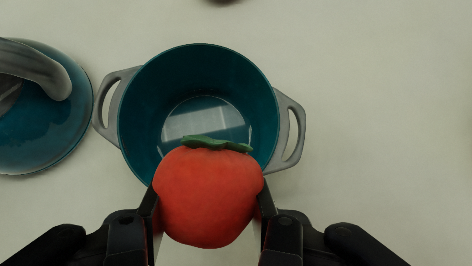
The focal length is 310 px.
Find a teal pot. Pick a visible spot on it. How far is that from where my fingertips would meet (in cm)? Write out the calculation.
Where the fingertips would meet: at (209, 193), depth: about 15.6 cm
Teal pot: at (229, 106), depth: about 29.9 cm
Ahead = object depth - fingertip depth = 29.9 - 15.6 = 14.3 cm
Right of the fingertips: about 1.6 cm
Down from the fingertips: about -3.9 cm
Total distance = sqrt(ahead^2 + right^2 + down^2) = sqrt(14.3^2 + 1.6^2 + (-3.9)^2) = 14.9 cm
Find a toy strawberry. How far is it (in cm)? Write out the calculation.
Pixel: (221, 207)
Edges: (195, 246), (216, 139)
Apparent span = sqrt((216 - 195)^2 + (246 - 139)^2) = 109 px
Real span: about 4.8 cm
Distance = focal length * real span / apparent span = 310 * 4.8 / 109 = 13.7 cm
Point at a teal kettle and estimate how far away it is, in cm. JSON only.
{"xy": [23, 140], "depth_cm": 24.1}
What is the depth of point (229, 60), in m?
0.24
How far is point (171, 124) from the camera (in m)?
0.29
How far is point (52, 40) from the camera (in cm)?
32.5
